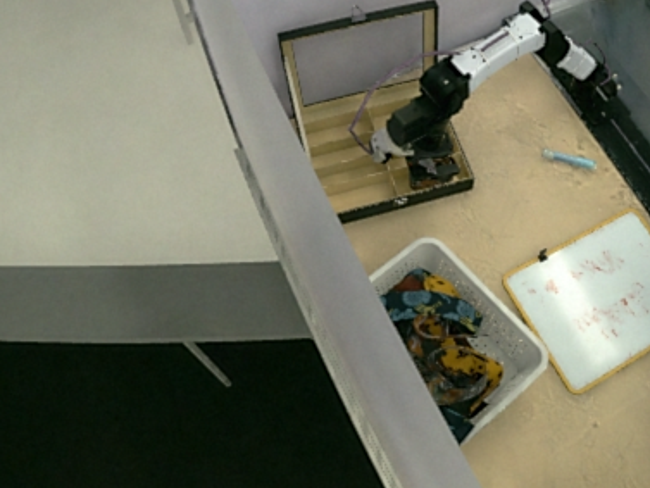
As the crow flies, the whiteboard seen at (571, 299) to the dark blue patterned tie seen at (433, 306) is 0.3 m.
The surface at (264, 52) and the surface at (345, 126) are 0.3 m apart.
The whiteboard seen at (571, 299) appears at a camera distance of 1.3 m.
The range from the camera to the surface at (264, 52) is 1.3 m.
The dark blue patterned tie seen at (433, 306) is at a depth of 1.2 m.
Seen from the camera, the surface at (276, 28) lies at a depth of 1.3 m.
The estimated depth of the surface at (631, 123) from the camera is 1.5 m.
